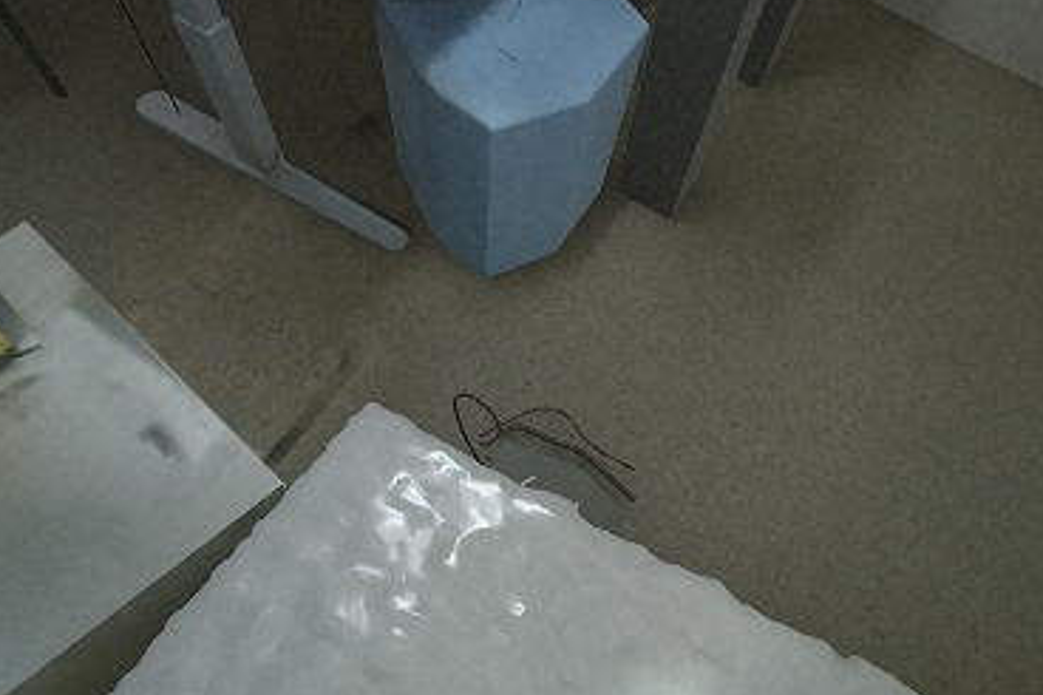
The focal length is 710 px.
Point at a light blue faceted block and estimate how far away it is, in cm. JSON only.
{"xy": [517, 66], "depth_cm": 113.3}
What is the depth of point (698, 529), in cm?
128.6
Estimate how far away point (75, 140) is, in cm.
146.0
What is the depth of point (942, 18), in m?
1.986
